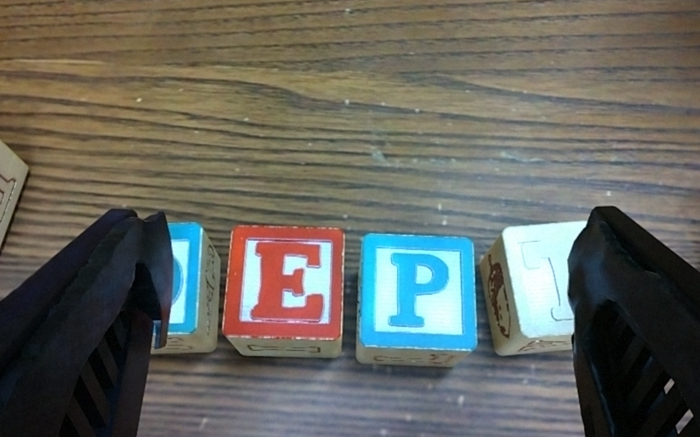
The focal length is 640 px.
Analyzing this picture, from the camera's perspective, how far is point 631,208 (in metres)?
0.207

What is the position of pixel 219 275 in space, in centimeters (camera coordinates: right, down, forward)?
(-4.0, 1.7, 19.5)

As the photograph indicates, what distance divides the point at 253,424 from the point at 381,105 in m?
0.110

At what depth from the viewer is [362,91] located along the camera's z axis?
0.221 m

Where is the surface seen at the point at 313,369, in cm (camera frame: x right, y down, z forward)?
(-1.1, 4.4, 18.7)

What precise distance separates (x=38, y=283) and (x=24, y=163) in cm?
15.5

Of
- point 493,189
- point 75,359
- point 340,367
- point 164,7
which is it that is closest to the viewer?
point 75,359

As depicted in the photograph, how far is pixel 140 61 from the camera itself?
22.3 cm

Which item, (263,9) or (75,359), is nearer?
(75,359)

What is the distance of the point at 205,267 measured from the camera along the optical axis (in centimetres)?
17.2

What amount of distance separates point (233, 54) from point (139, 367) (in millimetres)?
156

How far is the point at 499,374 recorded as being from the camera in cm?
18.8

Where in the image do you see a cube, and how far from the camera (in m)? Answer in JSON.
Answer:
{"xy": [422, 295], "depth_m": 0.165}

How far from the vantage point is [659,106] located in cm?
22.1

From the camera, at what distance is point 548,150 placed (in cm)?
21.4

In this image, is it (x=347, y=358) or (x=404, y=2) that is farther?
(x=404, y=2)

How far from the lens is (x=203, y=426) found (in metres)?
0.181

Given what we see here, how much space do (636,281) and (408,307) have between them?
0.090 meters
